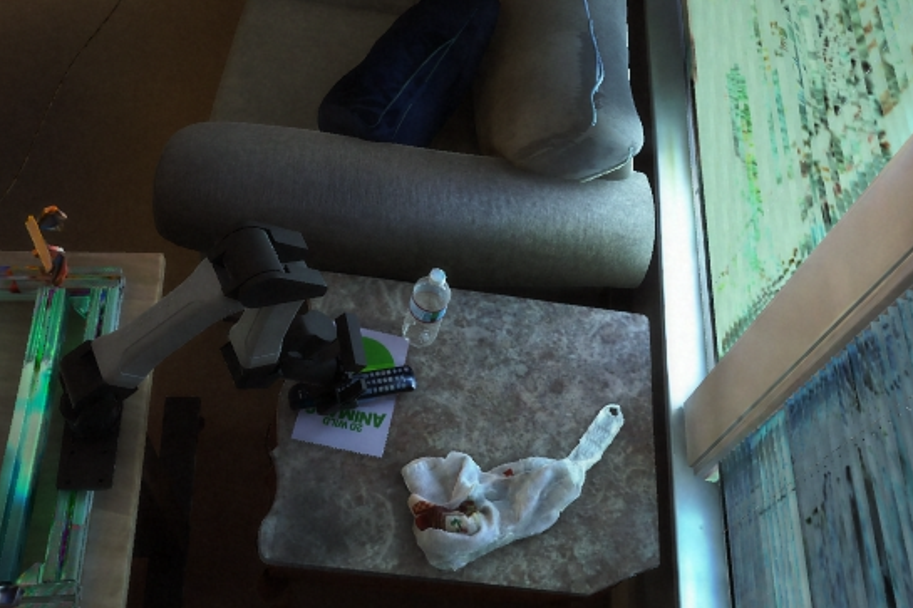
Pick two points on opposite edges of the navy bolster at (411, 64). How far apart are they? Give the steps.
Real size: about 21.7 cm
Endpoints: (382, 36), (457, 107)
Size in pixels = sqrt((457 - 382)^2 + (107 - 36)^2) = 103 px
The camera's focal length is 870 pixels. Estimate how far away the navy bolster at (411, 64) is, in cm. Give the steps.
Depth = focal length * real size / size in pixels = 870 * 21.7 / 103 = 183.3 cm
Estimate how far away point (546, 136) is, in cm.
155.4
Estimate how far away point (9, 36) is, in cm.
250.6
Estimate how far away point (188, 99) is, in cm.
249.6
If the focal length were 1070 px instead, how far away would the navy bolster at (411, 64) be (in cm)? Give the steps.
Depth = focal length * real size / size in pixels = 1070 * 21.7 / 103 = 225.4 cm
